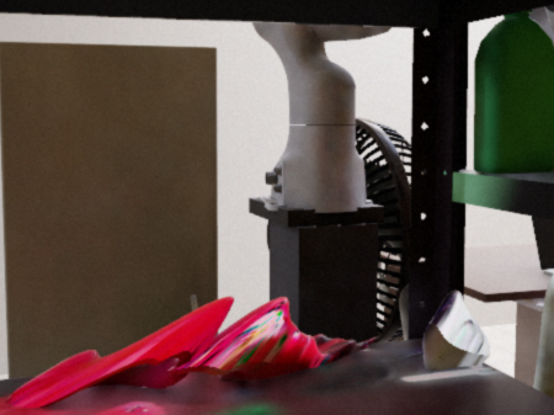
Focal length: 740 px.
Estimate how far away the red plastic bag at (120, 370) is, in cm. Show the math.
Real size ≈ 17.8 cm
Edges: (26, 407), (215, 334)
Size in pixels = √((215 - 26)² + (407 - 334)²) = 203 px
Distance = focal length · real size / size in pixels = 740 · 17.8 / 203 = 64.9 cm
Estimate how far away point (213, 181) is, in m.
1.470
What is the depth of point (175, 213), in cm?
145.2
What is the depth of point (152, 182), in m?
1.432
